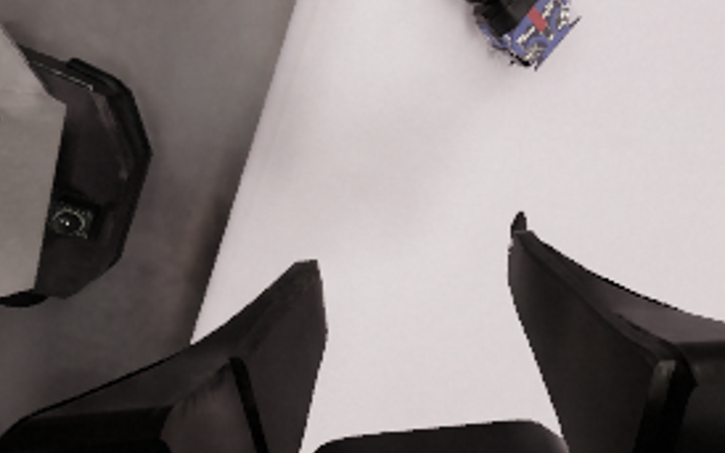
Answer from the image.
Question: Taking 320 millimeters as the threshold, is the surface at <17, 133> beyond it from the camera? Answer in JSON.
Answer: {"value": true}

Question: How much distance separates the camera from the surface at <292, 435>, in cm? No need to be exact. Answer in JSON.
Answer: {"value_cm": 10}

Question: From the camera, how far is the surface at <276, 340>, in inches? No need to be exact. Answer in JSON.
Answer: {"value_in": 3}

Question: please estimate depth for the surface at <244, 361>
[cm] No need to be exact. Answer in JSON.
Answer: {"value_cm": 7}

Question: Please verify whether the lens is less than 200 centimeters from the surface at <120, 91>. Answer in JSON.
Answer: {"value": true}

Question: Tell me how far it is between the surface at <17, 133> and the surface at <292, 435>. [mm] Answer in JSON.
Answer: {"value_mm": 892}

